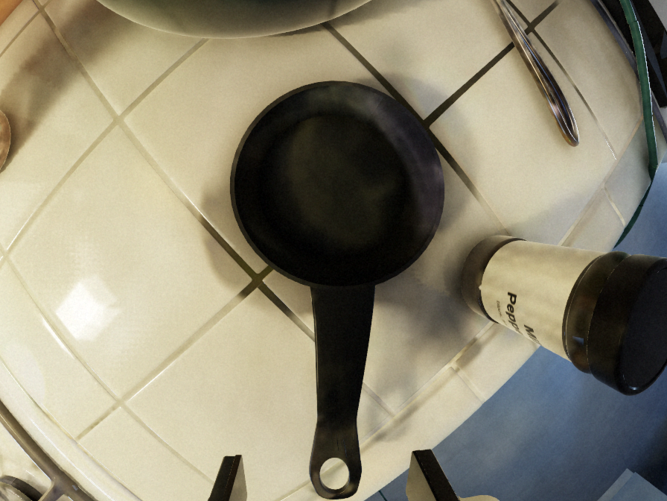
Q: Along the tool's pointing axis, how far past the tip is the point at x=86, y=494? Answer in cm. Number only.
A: 6.7
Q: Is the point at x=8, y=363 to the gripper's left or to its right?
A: left
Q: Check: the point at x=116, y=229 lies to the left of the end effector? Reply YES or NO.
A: YES.
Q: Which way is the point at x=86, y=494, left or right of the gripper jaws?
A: left
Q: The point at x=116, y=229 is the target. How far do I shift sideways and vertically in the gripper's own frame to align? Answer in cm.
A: left 10.4 / up 8.3
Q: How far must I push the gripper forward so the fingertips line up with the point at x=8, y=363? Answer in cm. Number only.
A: 5.9
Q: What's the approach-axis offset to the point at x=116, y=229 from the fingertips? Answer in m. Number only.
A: 0.060
